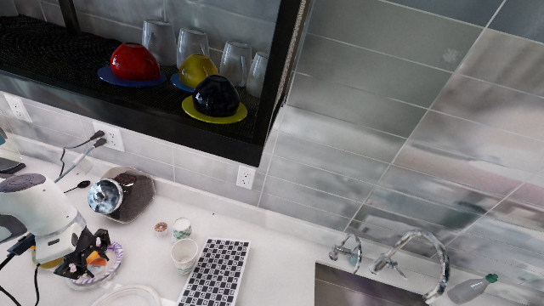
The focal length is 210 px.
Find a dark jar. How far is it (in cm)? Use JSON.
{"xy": [138, 186], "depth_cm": 87.5}
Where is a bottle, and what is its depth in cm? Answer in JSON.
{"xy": [478, 286], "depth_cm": 84.3}
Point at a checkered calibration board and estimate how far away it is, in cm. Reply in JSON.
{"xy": [220, 278], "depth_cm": 76.5}
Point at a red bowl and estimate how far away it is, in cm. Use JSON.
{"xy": [127, 59], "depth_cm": 44.5}
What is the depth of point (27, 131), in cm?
98.5
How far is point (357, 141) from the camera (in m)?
0.715
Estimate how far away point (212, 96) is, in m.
0.387
